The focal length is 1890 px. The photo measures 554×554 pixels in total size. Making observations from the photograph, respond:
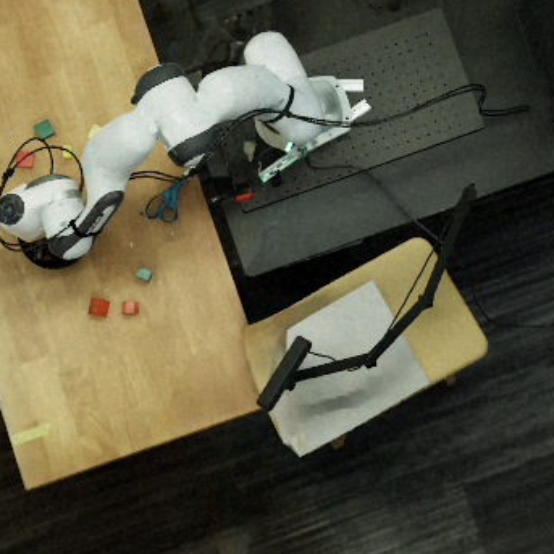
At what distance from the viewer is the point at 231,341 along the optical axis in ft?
14.419

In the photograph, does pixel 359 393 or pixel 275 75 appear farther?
pixel 359 393

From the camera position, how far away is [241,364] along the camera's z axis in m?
4.388

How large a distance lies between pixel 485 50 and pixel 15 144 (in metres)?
1.134

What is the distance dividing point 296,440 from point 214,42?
96.1 cm

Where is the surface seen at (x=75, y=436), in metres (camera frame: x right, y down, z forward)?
(-0.465, 0.368, 4.370)

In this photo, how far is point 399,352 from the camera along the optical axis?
4.356 metres

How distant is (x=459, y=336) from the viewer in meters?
4.364

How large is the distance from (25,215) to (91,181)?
7.96 inches

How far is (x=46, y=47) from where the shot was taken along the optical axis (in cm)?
448.8

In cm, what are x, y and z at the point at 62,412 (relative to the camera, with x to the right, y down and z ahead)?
(-49.5, 31.3, 437.7)

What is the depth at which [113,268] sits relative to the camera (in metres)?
4.419

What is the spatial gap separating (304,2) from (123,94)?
0.483m

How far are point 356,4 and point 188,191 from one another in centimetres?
60.2

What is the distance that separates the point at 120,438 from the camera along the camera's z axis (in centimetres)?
436.9

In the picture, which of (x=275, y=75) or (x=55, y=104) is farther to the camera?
(x=55, y=104)

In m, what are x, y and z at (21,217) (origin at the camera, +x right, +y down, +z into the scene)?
(-0.539, -0.126, 4.005)

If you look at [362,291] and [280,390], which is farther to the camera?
[362,291]

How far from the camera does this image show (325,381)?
171.23 inches

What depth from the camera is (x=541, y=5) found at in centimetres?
447.1

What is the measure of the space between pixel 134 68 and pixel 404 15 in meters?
0.654
